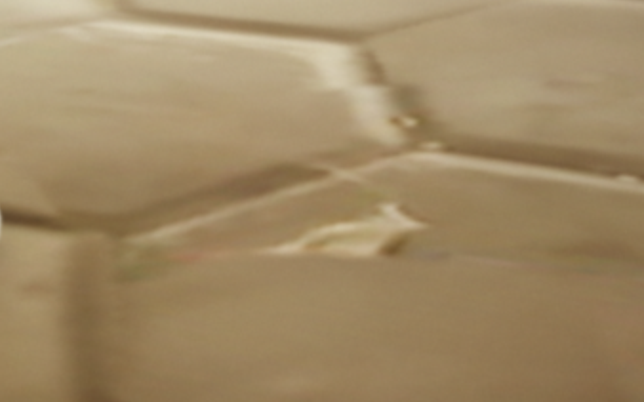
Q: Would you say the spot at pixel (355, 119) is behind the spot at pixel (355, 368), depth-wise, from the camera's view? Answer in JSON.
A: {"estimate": true}
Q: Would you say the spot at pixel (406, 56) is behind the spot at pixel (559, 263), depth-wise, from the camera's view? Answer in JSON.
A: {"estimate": true}
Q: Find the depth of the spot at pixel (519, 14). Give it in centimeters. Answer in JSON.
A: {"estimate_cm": 55.0}
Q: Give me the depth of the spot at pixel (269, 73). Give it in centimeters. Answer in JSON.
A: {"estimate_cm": 50.0}
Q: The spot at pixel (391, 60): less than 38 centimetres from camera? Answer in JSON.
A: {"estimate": false}
